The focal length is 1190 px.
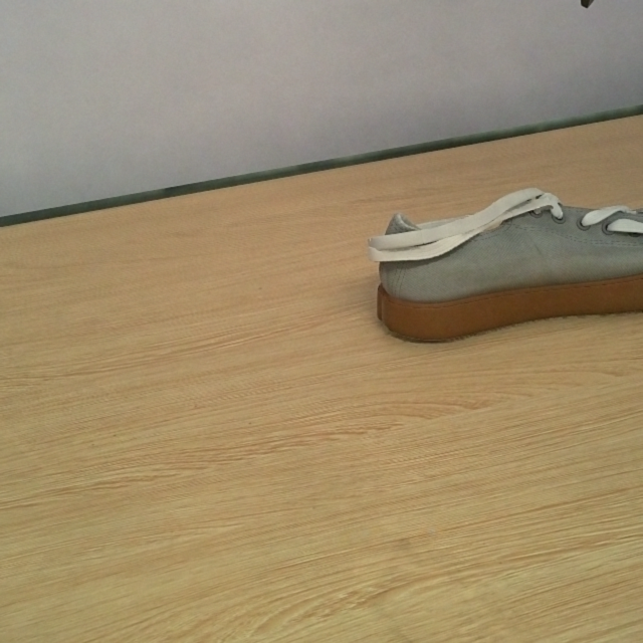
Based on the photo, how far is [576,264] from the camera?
0.745 metres

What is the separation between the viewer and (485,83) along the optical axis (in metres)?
1.052

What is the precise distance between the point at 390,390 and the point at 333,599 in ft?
0.593

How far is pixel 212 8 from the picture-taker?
0.946 meters

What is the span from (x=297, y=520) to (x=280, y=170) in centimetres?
47.9

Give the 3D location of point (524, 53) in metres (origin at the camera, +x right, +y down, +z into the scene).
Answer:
(0.179, -0.236, 1.050)

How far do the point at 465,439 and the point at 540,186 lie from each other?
0.360 m

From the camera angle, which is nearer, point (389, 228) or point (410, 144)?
point (389, 228)

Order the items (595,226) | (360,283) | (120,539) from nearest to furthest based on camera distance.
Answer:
(120,539)
(595,226)
(360,283)

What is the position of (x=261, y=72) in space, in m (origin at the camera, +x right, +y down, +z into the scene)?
(-0.049, -0.205, 0.983)

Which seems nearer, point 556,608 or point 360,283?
point 556,608

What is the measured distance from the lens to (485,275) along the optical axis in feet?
2.413

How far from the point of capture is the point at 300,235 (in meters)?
0.904

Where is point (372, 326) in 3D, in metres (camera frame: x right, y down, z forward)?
(0.033, 0.003, 0.776)

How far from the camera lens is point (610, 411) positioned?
0.675 meters

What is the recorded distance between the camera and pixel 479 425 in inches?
26.38

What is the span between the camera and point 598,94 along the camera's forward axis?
1.093 m

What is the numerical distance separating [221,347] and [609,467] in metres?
0.262

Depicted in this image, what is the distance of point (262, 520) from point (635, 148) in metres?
0.566

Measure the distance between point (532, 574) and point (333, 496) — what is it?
0.376 feet

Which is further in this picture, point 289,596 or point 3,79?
point 3,79

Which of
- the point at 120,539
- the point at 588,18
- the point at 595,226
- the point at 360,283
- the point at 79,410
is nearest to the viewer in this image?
the point at 120,539

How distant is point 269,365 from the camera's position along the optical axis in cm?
74.1
